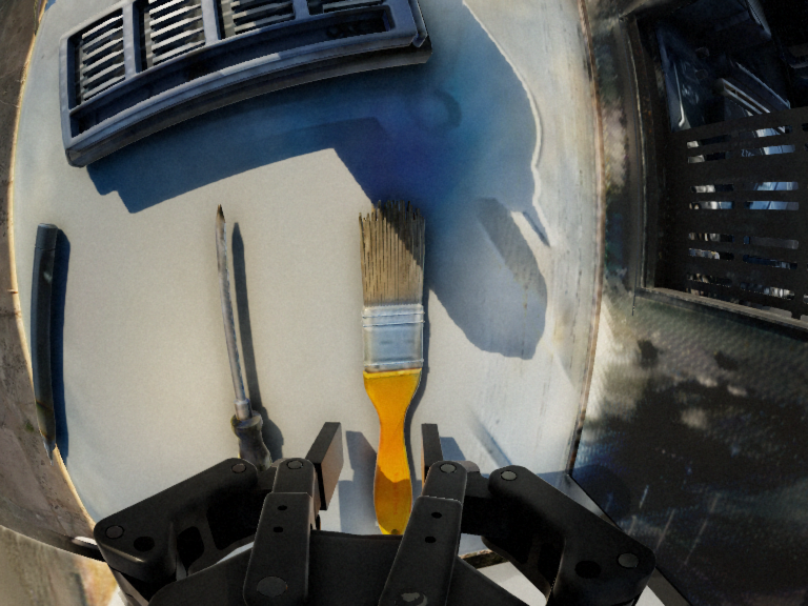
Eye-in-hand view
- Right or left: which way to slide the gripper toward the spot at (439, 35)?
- Should be right.
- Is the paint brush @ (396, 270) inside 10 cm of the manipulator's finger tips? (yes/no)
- Yes.
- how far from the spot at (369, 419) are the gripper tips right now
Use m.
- Looks like 0.019 m.
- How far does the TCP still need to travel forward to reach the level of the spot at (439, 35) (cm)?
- Approximately 1.1 cm.
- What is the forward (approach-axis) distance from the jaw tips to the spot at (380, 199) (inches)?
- 0.4 in ahead.
